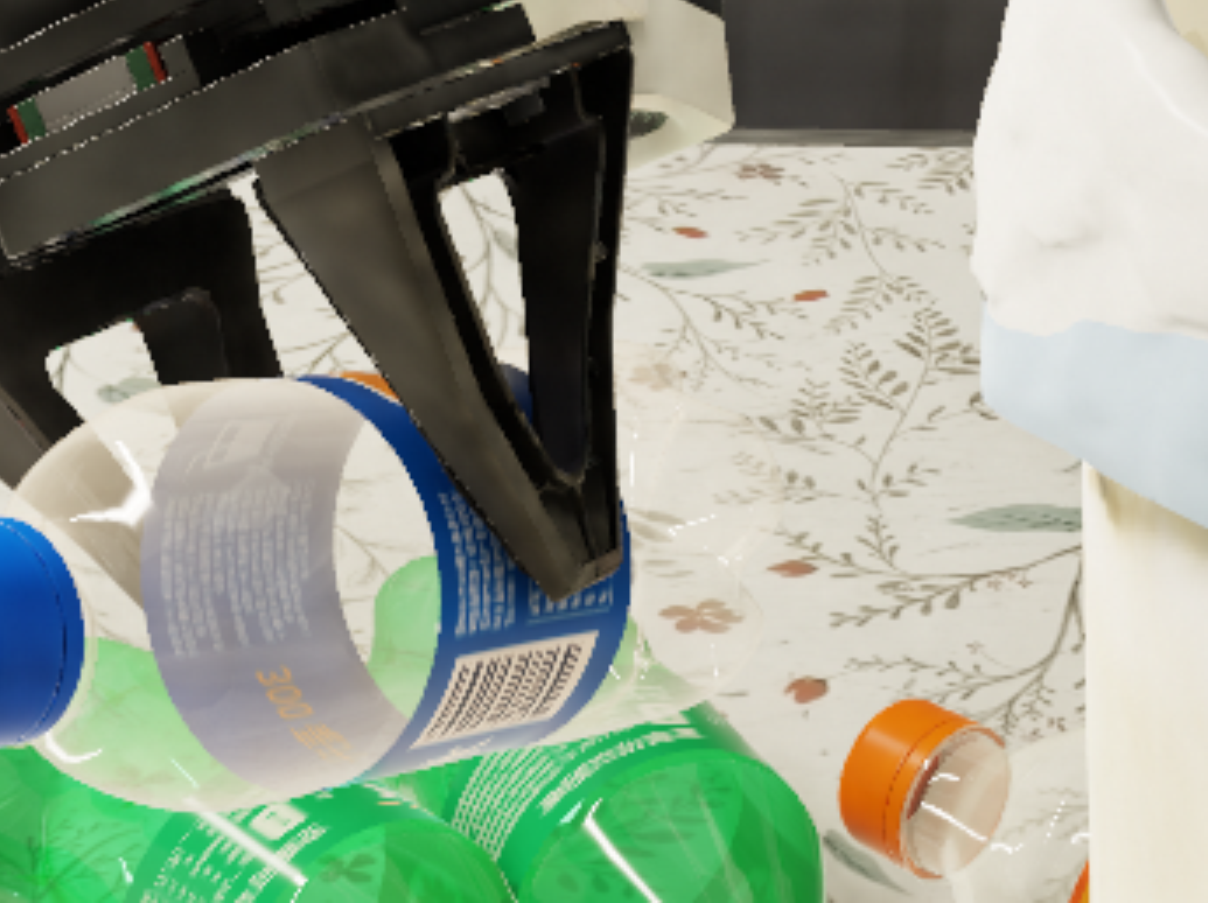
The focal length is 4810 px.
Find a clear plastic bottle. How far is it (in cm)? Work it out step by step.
Location: (299, 617)
Opposite edges: (357, 371), (430, 766)
Span in the image = √((430 - 357)² + (766 - 371)²) = 402 px
Actual span ≈ 5.7 cm
Depth = focal length × actual span / span in the image = 4810 × 5.7 / 402 = 68.2 cm
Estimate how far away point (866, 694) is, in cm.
100.4
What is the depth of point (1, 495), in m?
1.086
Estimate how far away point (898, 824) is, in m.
0.882
